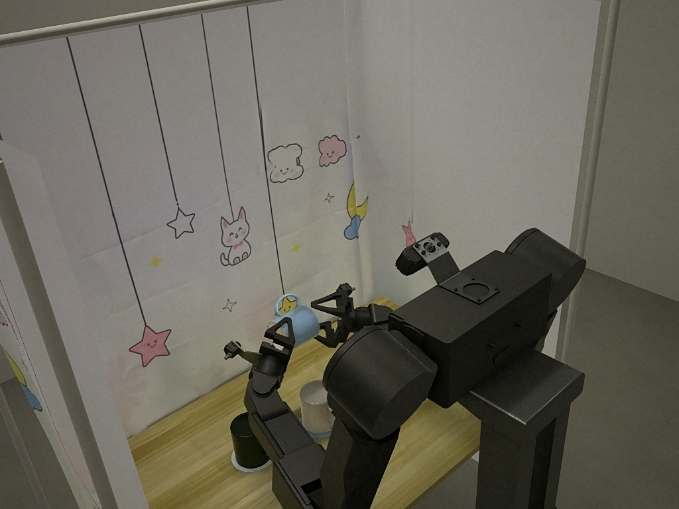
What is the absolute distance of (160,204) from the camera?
4.647 feet

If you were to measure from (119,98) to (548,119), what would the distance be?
88.2cm

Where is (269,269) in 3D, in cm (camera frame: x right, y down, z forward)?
(-18.5, 4.0, 170.9)

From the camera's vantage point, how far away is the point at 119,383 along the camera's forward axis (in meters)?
1.485

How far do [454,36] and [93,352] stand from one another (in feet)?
3.617

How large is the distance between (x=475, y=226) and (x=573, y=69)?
0.479 m

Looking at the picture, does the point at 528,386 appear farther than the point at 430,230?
No

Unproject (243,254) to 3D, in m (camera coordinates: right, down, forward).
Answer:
(-0.242, 0.001, 1.618)

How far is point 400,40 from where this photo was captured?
1.622 meters

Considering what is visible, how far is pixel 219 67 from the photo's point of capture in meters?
1.407

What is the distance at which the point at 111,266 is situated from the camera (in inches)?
54.68

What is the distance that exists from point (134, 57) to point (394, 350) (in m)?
0.816

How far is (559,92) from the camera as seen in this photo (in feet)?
4.329

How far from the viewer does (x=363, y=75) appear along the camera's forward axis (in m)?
1.750

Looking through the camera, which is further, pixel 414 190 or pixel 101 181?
pixel 414 190

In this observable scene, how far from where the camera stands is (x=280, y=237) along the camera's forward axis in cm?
169.8

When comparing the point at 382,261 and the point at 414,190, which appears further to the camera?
the point at 382,261

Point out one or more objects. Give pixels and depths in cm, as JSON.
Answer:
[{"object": "blue mug", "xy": [303, 331], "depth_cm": 144.0}]
